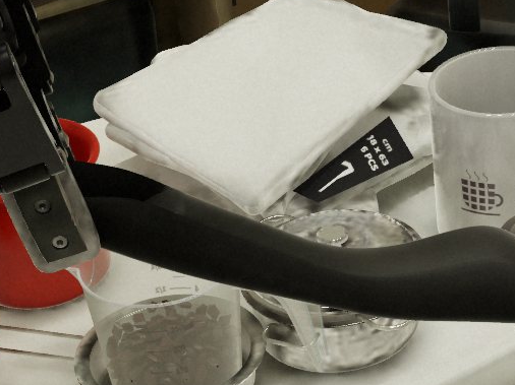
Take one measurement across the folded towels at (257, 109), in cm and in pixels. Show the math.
Physical size ≈ 18.4 cm
Edges: (157, 164), (418, 23)
Size in pixels = √((418 − 157)² + (164 − 23)²) = 297 px
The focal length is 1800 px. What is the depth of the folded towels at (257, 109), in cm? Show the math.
Depth = focal length × physical size ÷ size in pixels = 1800 × 18.4 ÷ 297 = 111.5 cm
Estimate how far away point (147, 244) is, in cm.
58.2
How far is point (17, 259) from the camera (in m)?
1.011
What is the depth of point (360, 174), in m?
1.033
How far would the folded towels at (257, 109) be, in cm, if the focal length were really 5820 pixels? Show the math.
Depth = focal length × physical size ÷ size in pixels = 5820 × 18.4 ÷ 297 = 360.6 cm
